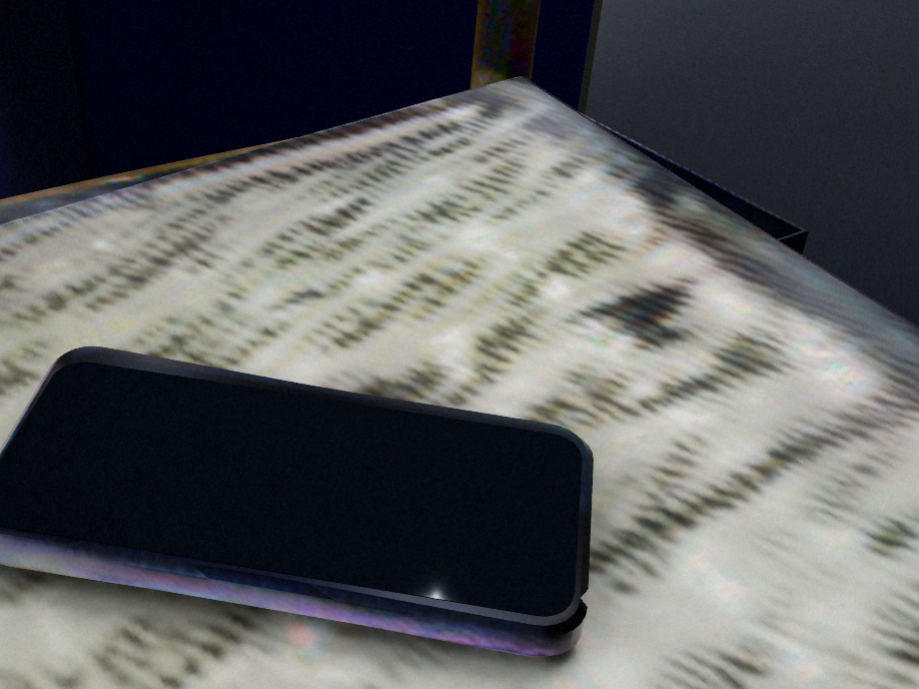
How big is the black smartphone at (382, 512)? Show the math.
True size ≈ 14.0 cm
Endpoints: (1, 446), (589, 548)
Apparent size = √((589 − 1)² + (548 − 446)²) = 597 px
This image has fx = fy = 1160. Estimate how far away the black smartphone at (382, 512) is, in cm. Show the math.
Depth = focal length × true size / apparent size = 1160 × 14.0 / 597 = 27.2 cm
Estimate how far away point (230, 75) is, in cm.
57.1
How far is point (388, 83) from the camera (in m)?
0.631
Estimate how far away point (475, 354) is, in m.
0.336
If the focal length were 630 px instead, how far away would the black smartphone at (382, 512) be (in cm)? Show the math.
Depth = focal length × true size / apparent size = 630 × 14.0 / 597 = 14.8 cm
